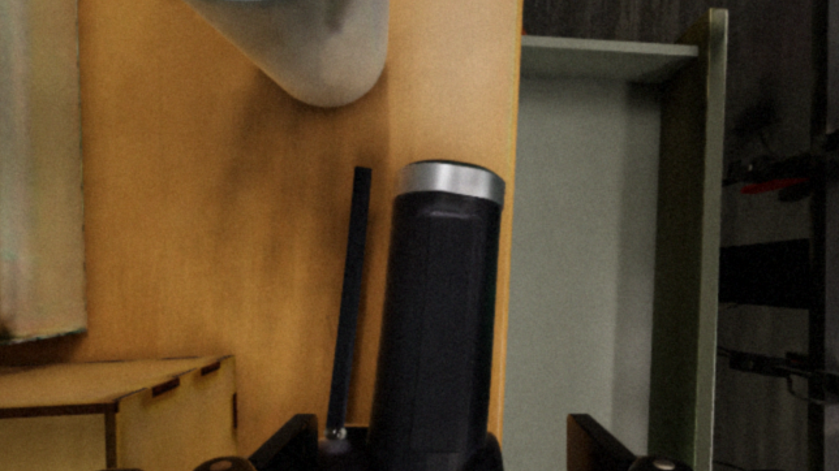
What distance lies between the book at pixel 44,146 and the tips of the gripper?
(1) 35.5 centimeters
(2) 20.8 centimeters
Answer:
(2)
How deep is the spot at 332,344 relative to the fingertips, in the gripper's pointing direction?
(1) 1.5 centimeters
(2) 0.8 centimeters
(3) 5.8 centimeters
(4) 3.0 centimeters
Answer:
(3)
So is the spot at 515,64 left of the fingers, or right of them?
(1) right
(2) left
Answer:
(1)
